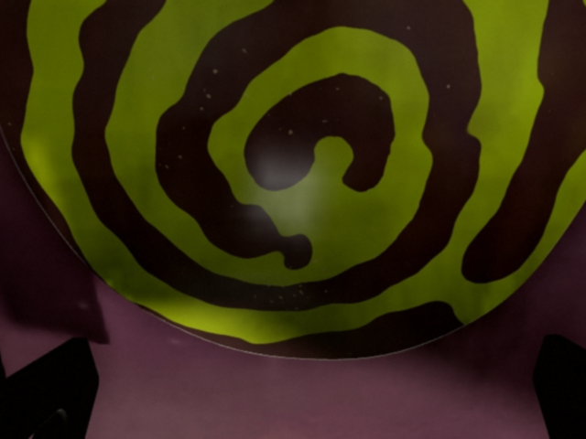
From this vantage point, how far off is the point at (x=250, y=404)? About 0.130 metres
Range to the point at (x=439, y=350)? About 0.120 metres
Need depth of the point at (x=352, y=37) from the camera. About 0.077 metres
